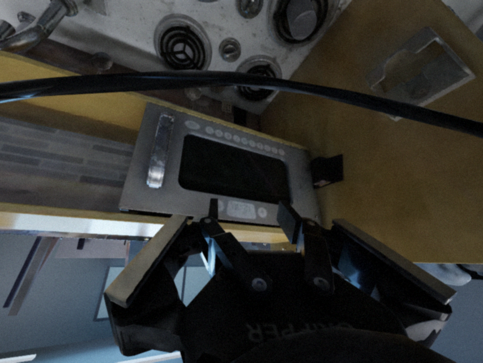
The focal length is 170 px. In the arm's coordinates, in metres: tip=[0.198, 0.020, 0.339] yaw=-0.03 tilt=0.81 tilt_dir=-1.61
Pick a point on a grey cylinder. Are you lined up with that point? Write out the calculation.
Grey cylinder: at (303, 10)
Where the gripper would land if it went straight down: (241, 2)
Error right in the picture ≈ 0.101 m
Error up in the picture ≈ 0.022 m (as if seen from straight overhead; perspective puts the point's pixel below the landing spot)
Picture right, in the arm's axes = (cos(yaw), sin(yaw)) = (cos(-0.03), sin(-0.03)) = (1.000, -0.030)
Picture up, in the arm's axes = (-sin(yaw), cos(yaw)) = (0.030, 1.000)
Move = error right × picture right + error up × picture up = 0.101 × (1.000, -0.030) + 0.022 × (0.030, 1.000) = (0.102, 0.019) m
Goal = tip + move = (0.198, 0.020) + (0.102, 0.019) = (0.300, 0.039) m
Distance to move = √(0.102² + 0.019²) = 0.104 m
Lined up (within 0.02 m)? 0.104 ≥ 0.02, so no
